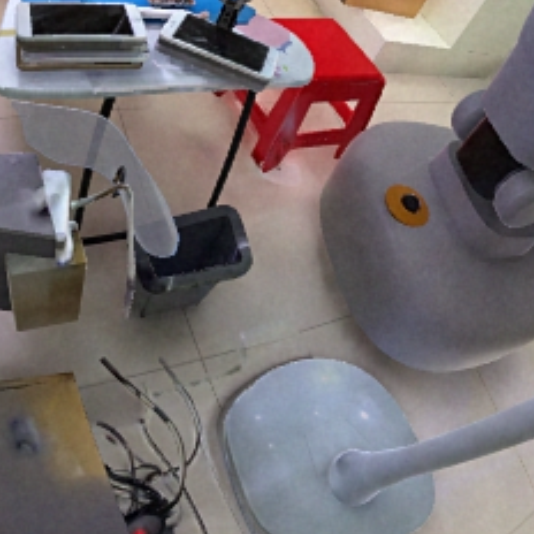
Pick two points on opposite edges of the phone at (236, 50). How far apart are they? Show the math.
True size ~ 15.4 cm
Edge pixels: (168, 22), (275, 66)
Size in pixels = sqrt((275 - 168)**2 + (66 - 22)**2) = 116 px
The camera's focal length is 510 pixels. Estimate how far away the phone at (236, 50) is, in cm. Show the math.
Depth = focal length * true size / size in pixels = 510 * 15.4 / 116 = 67.7 cm
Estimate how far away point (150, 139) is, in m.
1.131
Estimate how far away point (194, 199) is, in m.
1.078
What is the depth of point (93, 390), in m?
0.769
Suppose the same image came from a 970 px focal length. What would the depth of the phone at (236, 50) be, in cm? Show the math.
Depth = focal length * true size / size in pixels = 970 * 15.4 / 116 = 128.8 cm
